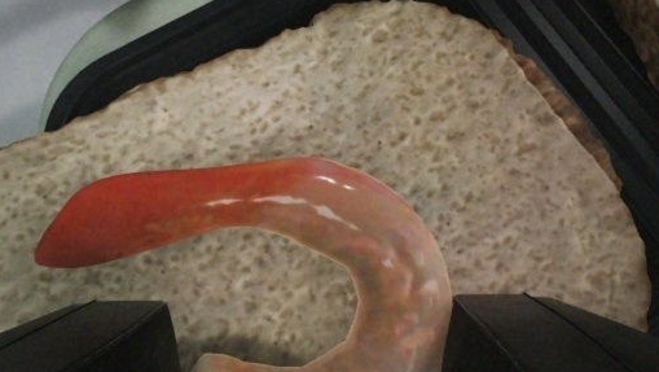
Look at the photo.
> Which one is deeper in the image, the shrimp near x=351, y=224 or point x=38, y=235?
point x=38, y=235
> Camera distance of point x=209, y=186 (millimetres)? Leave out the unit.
62
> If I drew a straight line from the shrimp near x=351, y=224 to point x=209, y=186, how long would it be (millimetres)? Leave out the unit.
17
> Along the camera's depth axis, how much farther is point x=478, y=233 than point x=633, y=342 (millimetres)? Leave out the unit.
61
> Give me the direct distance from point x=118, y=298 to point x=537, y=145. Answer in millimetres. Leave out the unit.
90
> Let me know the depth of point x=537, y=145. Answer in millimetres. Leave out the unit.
113
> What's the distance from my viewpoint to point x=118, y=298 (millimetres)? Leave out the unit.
102
